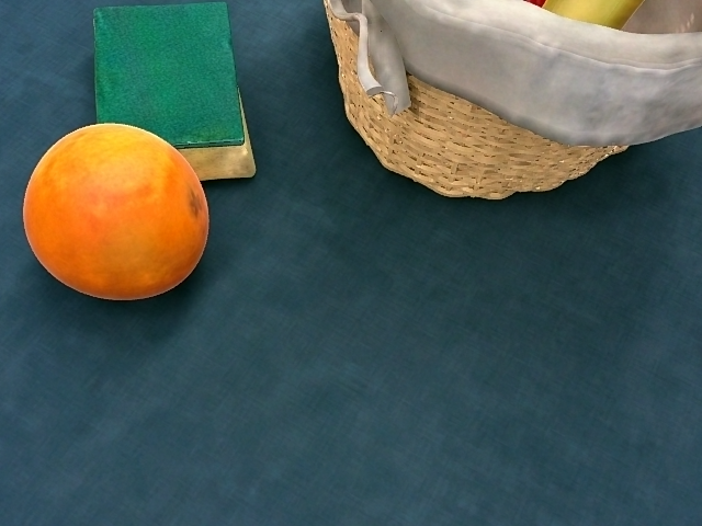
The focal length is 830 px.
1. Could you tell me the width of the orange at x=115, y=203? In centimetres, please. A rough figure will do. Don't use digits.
Seven centimetres.
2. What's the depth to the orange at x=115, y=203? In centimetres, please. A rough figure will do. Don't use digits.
Thirty-two centimetres.
